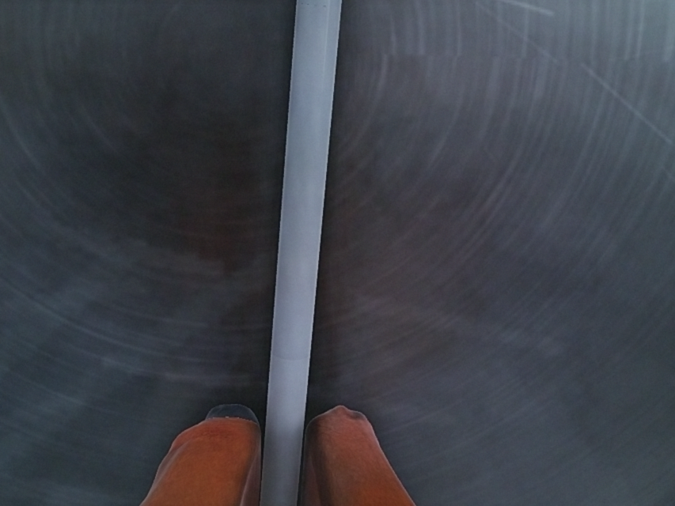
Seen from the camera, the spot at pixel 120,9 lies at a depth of 110 millimeters.
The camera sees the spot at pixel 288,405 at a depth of 109 millimeters.
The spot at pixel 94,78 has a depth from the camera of 114 millimeters.
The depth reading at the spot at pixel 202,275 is 125 millimeters.
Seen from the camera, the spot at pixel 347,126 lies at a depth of 117 millimeters.
